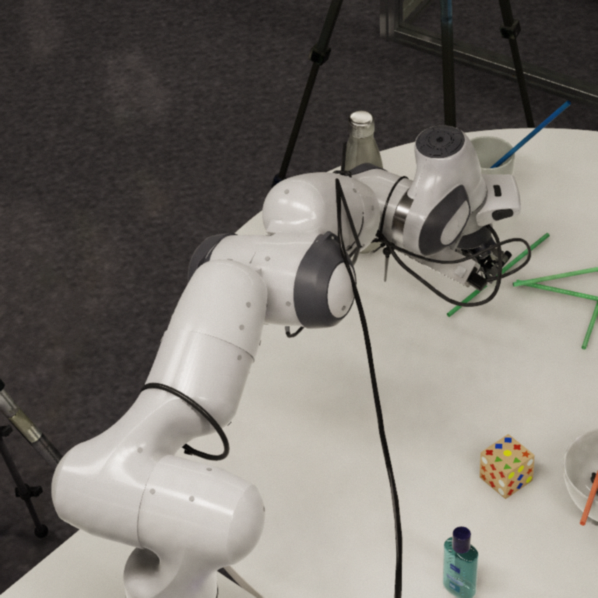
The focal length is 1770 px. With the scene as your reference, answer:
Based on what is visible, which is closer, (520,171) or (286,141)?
(520,171)

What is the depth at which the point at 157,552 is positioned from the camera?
200.9cm

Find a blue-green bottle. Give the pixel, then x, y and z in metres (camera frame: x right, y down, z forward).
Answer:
(458, 575), at (0.208, 0.361, 2.309)

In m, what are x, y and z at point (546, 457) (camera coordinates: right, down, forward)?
(0.354, 0.226, 2.522)

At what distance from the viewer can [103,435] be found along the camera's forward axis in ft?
6.68

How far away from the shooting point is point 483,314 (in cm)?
274.5

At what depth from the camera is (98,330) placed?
3.82 meters

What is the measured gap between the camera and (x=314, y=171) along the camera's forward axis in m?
4.20

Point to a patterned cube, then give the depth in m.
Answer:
(513, 473), 2.442 m

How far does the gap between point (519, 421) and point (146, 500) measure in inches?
30.43

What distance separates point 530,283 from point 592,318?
119mm

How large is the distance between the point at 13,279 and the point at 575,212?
4.961 ft

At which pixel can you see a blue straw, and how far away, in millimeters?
[497, 163], 2894 millimeters

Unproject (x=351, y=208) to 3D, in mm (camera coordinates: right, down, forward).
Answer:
(66, -115, 2233)

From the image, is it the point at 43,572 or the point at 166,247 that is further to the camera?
the point at 166,247

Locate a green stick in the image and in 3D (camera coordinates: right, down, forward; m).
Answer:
(570, 274), at (0.428, -0.039, 2.784)

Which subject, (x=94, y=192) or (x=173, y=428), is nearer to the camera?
(x=173, y=428)

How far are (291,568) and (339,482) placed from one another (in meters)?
0.17

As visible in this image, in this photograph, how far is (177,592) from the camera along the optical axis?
2.05 meters

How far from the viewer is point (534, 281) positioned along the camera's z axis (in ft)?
9.11

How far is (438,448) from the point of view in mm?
2542
